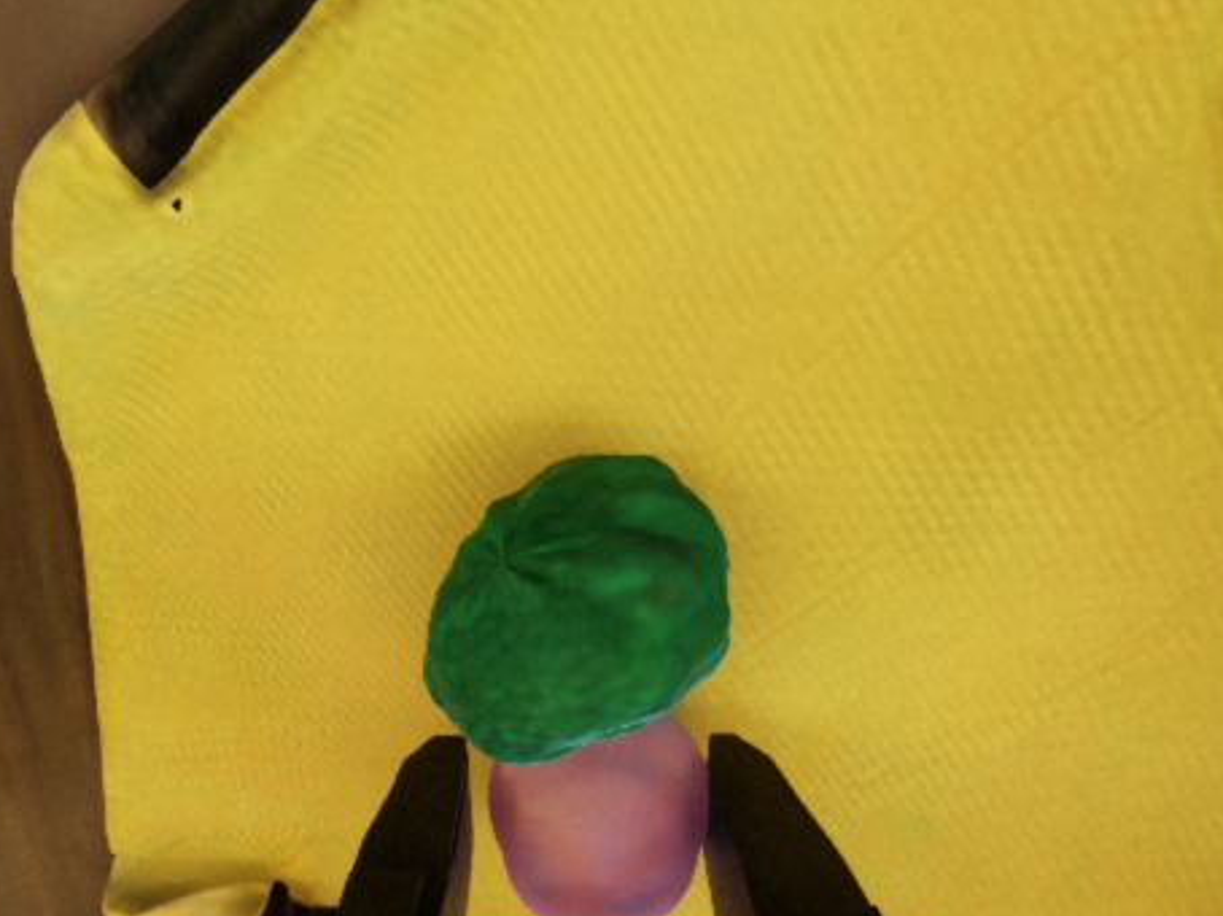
narrower than 0.02 m, the green toy broccoli? Reply YES or NO.
NO
Need depth of the green toy broccoli from the camera. In m, please. Digits only.
0.108
